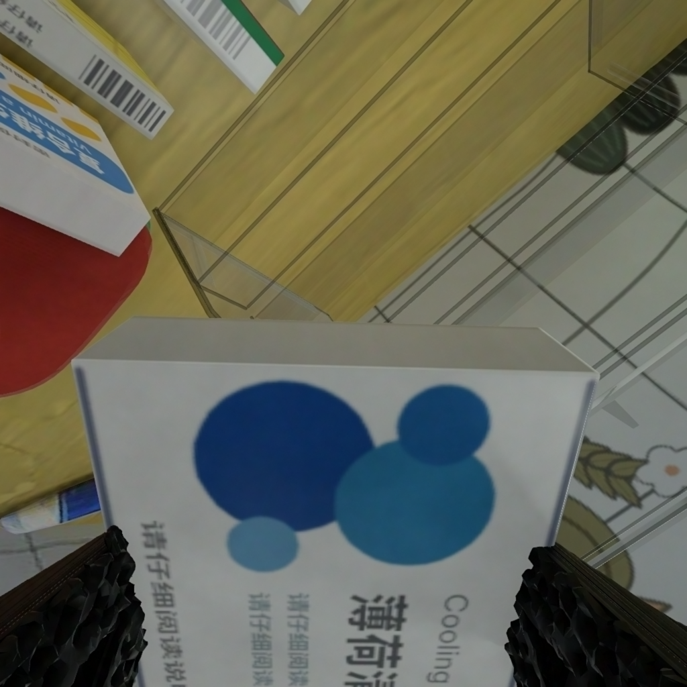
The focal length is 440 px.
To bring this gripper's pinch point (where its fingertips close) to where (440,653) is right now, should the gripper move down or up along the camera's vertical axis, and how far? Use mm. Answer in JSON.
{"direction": "down", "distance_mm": 20}

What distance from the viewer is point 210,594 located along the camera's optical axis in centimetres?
7.9

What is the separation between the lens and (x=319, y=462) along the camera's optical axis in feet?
0.227

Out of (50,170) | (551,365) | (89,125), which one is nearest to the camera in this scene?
(551,365)

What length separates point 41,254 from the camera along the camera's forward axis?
0.185 m

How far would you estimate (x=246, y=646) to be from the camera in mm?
84

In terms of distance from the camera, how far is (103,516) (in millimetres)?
72

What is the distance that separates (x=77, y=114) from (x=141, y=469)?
0.612 ft

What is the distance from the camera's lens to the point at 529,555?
7.7 cm

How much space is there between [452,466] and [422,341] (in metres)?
0.021

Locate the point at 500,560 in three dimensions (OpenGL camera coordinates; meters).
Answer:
(0.027, -0.038, -0.077)

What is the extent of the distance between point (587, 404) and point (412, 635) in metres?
0.055

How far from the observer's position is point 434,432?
2.66 inches

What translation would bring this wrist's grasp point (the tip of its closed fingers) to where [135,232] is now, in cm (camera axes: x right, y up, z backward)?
(-7.6, 8.2, -7.4)

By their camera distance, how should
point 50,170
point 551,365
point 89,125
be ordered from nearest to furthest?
point 551,365, point 50,170, point 89,125

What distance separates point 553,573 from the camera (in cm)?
7.1

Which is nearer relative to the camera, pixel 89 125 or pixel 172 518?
pixel 172 518

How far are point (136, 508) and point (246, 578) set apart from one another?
0.023 m

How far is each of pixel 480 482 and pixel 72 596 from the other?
0.061m

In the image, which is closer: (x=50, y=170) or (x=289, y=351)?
(x=289, y=351)

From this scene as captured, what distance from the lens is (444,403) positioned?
0.216ft

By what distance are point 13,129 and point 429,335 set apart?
0.463 ft

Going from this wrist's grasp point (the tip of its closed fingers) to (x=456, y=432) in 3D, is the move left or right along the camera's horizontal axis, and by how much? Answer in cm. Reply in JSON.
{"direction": "right", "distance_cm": 2.0}

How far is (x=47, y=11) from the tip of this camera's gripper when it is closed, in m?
0.158

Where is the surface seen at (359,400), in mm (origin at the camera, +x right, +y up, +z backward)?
(2, -8, -65)

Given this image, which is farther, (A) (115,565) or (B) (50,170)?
(B) (50,170)

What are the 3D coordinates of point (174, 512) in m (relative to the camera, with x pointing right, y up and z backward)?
(-0.028, -0.027, -0.072)
